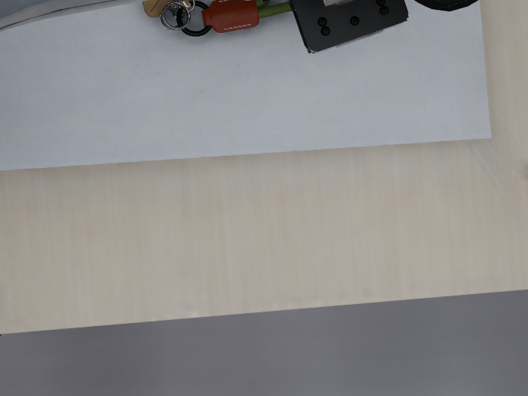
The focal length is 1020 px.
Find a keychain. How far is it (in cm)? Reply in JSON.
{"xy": [222, 14], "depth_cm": 74.2}
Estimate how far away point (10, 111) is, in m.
0.741
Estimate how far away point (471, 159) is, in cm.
77.7
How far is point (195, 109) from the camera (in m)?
0.748
